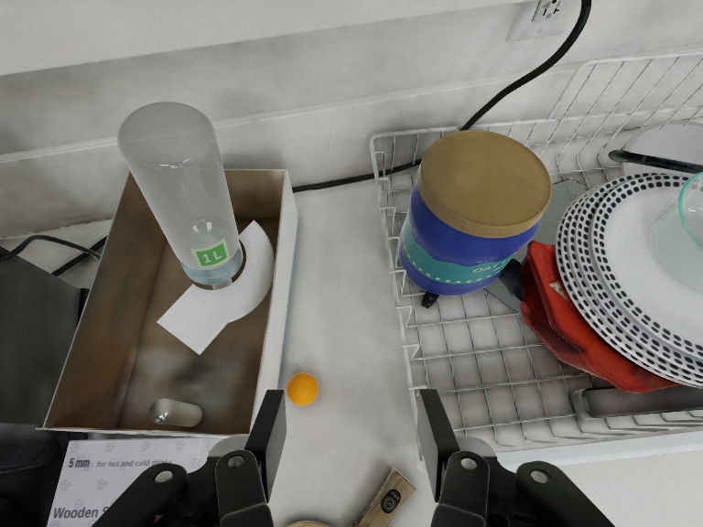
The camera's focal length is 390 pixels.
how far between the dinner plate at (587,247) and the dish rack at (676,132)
12.2 in

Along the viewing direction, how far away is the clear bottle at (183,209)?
12.6 in

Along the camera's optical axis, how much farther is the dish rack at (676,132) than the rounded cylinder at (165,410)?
7.9 in

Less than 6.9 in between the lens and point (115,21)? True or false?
true

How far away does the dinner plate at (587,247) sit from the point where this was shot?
19.2 in

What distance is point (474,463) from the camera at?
4.5 in

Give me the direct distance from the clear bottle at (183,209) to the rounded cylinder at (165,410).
8.9 in

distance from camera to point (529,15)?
17.8 in

